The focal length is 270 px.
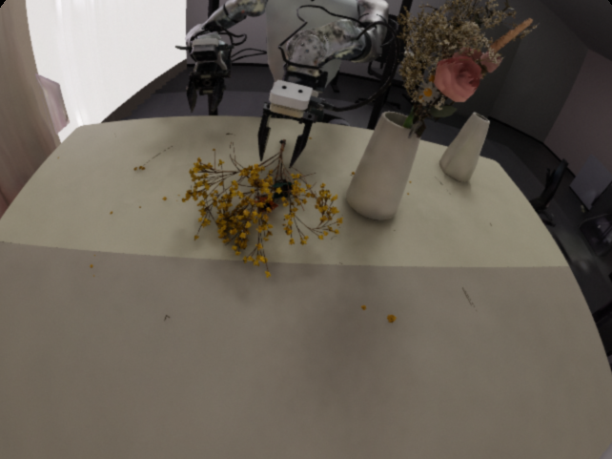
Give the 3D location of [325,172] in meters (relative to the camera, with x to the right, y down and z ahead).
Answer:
(0.032, -0.095, 0.434)

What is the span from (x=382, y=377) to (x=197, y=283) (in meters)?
0.213

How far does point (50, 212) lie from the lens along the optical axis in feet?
0.961

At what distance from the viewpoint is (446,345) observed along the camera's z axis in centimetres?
25.0

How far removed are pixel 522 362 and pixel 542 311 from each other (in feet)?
0.400

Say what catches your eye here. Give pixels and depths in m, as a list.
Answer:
- white vase (384, 183): 0.329 m
- flower bouquet (269, 205): 0.335 m

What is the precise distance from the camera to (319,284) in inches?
11.28

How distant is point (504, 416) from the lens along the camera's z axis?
189mm

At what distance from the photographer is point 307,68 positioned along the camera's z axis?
1.017 feet

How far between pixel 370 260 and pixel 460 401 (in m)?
0.199

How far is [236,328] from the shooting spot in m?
0.239

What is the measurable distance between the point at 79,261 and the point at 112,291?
7.8 centimetres

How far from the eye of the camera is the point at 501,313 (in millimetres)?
287

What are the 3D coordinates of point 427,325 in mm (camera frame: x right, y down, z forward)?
(138, 108, 266)

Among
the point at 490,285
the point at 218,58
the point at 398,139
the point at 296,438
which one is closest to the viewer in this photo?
the point at 296,438

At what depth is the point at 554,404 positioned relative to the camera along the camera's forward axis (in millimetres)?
190

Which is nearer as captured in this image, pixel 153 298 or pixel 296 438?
pixel 296 438

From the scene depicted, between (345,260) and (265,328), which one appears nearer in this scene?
(265,328)
